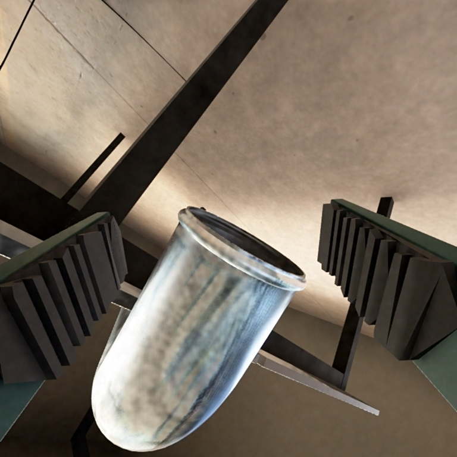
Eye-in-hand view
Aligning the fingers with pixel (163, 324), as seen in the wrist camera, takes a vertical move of 67 mm down.
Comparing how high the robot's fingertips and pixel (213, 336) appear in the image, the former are higher.
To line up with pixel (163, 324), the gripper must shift left.
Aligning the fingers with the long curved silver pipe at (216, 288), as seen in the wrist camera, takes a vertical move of 42 mm down.
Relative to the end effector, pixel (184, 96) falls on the left.
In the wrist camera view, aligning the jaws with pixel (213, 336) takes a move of 6 mm to the left and 70 mm down.
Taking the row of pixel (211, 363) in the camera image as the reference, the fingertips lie above it.
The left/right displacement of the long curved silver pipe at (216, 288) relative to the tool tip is 3 mm to the left.
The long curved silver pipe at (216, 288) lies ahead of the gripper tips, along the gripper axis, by 28 mm.
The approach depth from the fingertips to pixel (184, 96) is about 361 mm.
